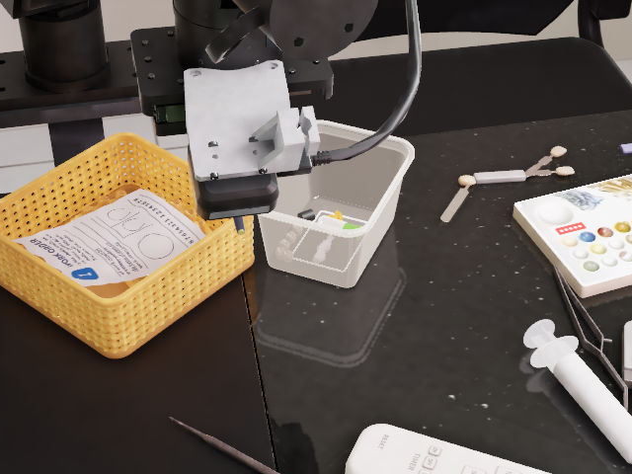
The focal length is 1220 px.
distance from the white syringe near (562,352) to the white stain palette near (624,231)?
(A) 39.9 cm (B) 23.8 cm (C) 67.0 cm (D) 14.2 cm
D

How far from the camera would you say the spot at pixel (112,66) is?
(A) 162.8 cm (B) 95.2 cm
B

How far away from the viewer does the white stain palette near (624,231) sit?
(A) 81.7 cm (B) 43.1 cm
A

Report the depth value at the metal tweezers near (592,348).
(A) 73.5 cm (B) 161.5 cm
A

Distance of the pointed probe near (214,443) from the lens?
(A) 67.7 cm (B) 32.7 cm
A

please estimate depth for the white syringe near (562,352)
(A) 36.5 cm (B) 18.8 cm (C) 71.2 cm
C

